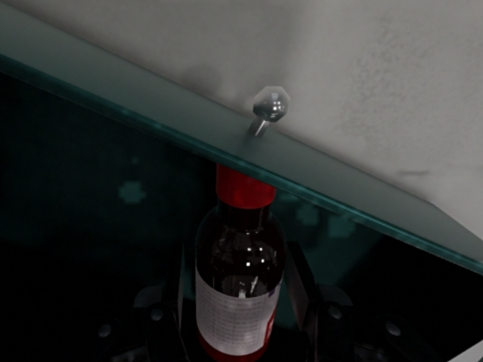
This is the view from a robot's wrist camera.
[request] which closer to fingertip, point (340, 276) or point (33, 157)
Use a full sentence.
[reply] Considering point (340, 276) and point (33, 157), the one nearest the gripper tips turns out to be point (340, 276).
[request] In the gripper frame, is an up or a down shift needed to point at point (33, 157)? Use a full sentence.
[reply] For pointing at point (33, 157), the required vertical shift in the gripper frame is up.
